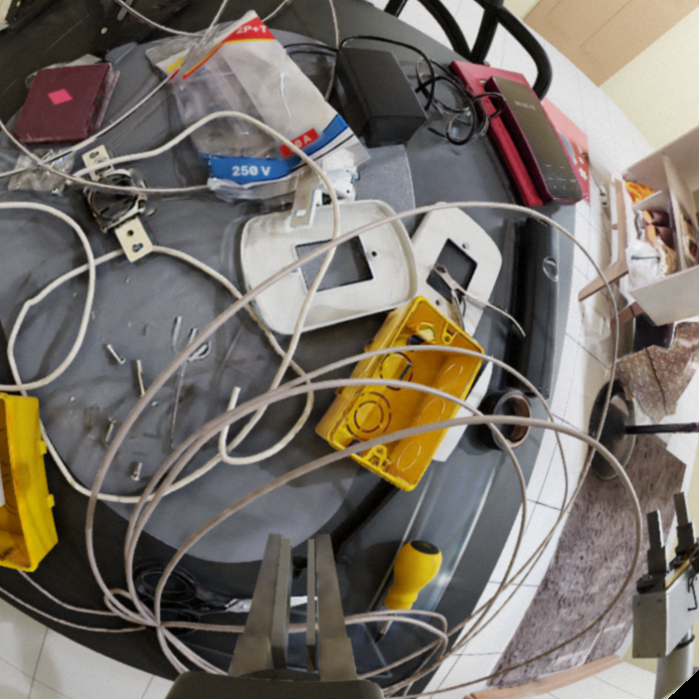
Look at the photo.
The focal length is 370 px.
Range to the grey wire coil at pixel x=244, y=409 in mm?
approximately 148 millimeters
what is distance of the spot at x=349, y=370 to the camera
[mm]
approximately 253 millimeters
Need depth of the scissors at pixel x=220, y=605 from the camera. [mm]
approximately 201 millimeters
Determine whether the yellow stubby screwdriver at pixel x=412, y=559 is positioned at a distance of less than 500 millimeters from the camera. Return a boolean.
true
